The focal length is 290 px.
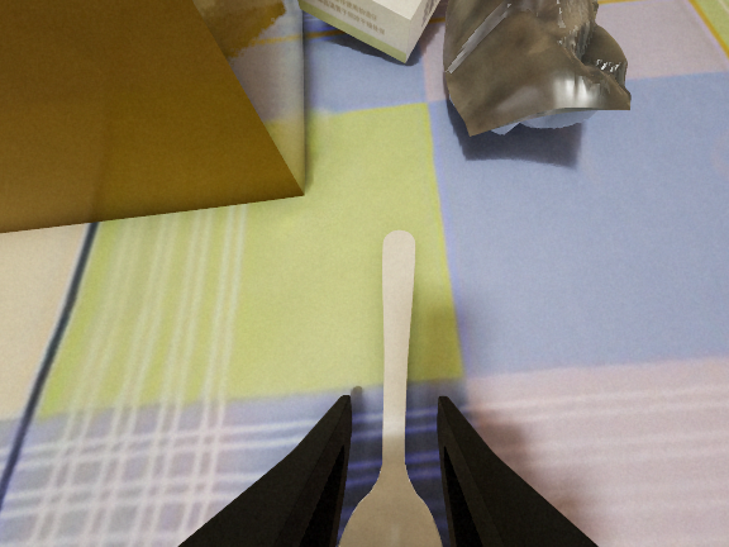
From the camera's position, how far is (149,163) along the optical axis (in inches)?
4.89

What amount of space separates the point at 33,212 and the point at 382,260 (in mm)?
159

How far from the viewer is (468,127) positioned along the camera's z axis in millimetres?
122

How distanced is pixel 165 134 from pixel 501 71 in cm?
13.4

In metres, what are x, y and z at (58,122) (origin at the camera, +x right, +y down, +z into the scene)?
(-0.095, -0.049, 0.105)

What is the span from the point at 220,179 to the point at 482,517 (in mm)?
146

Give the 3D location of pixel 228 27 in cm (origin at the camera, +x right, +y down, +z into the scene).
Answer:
(-3.8, -7.3, 9.1)

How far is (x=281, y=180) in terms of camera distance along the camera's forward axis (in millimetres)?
137

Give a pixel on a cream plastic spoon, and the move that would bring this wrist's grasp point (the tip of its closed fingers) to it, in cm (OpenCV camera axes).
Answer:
(380,526), offset (-0.5, 3.5, -0.6)

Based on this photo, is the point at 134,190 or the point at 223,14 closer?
the point at 223,14

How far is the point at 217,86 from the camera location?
0.311 feet

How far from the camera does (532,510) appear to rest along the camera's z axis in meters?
0.046

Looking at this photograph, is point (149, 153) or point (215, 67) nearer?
point (215, 67)

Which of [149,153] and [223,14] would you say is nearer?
[223,14]

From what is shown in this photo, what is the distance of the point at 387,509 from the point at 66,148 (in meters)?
0.168

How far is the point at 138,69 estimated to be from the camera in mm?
90

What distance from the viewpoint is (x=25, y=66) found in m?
0.089

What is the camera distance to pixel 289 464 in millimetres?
63
